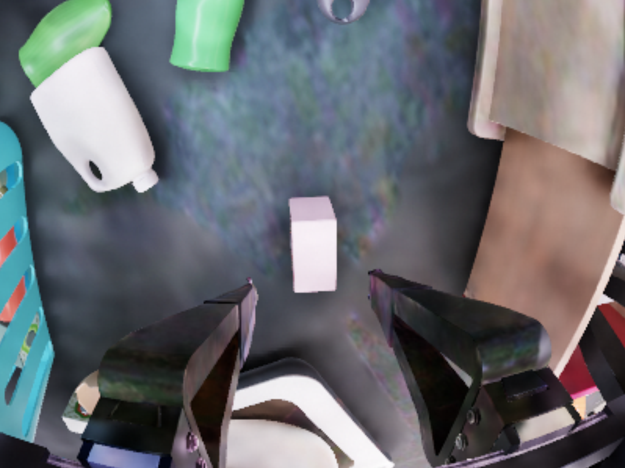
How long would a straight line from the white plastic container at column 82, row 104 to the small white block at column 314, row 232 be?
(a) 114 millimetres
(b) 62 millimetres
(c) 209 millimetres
(a) 114 millimetres
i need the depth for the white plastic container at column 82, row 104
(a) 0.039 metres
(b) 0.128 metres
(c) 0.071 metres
(b) 0.128 metres
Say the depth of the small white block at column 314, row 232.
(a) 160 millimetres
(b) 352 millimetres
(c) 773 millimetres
(a) 160 millimetres
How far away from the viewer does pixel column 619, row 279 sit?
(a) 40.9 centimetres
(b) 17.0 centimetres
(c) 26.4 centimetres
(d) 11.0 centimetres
(d) 11.0 centimetres
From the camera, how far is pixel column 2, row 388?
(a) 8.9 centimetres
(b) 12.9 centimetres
(b) 12.9 centimetres
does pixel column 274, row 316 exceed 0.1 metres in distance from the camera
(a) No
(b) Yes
(b) Yes
